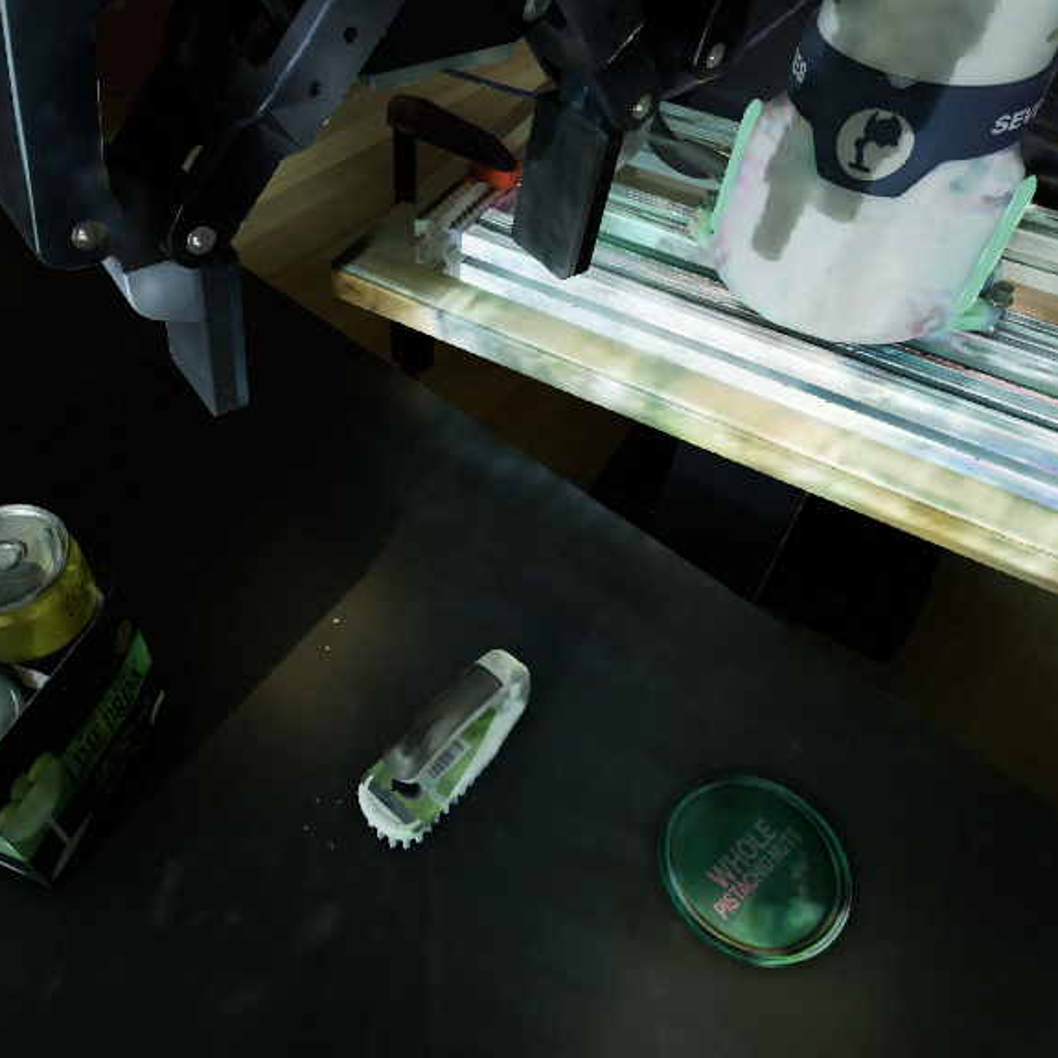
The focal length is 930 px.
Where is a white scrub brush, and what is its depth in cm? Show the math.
Pixel: (451, 735)
Endpoints: (375, 826), (521, 664)
Span in pixels = √((521 - 375)² + (826 - 664)²) = 218 px
Real span ≈ 10.0 cm
Depth = focal length × real span / span in pixels = 930 × 10.0 / 218 = 42.7 cm
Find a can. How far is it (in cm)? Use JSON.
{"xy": [19, 575], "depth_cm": 36.8}
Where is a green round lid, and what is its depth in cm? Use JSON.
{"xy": [764, 839], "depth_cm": 44.0}
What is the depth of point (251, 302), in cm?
70.8
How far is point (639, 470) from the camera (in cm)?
130.6
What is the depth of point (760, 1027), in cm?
39.4
